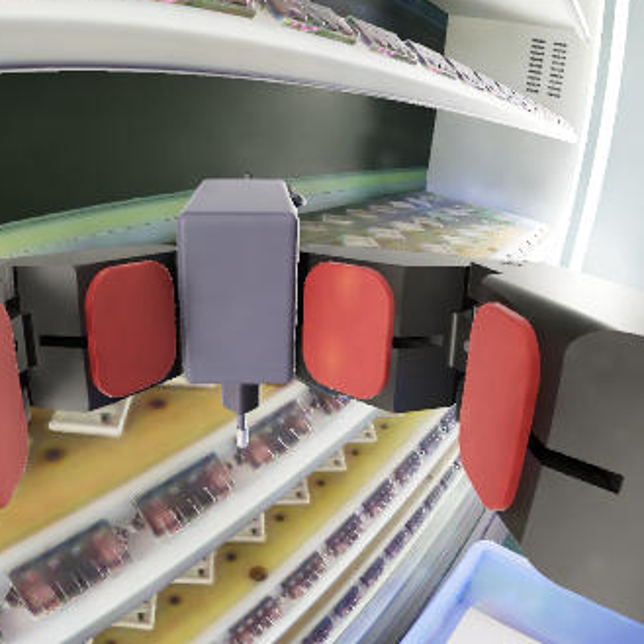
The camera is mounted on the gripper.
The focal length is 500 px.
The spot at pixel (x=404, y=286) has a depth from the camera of 0.117 meters.
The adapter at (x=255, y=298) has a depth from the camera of 0.135 meters.
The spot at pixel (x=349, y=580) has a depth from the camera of 0.693 meters.
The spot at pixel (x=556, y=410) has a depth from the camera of 0.064 meters.
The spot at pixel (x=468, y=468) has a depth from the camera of 0.090 meters.
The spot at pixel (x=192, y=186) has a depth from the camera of 0.589 meters.
